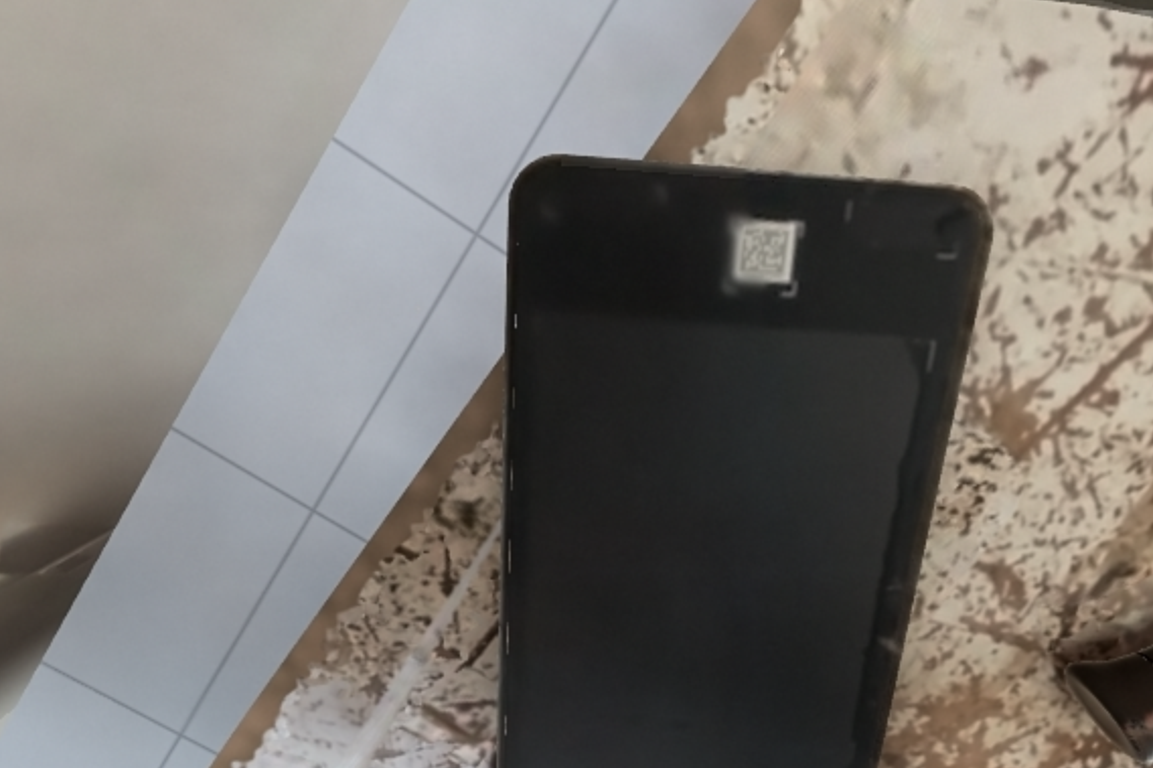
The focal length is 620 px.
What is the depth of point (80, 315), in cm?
56.1
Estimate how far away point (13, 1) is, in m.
0.358
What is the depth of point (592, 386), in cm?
9.8
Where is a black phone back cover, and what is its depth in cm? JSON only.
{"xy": [694, 339], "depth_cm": 9.6}
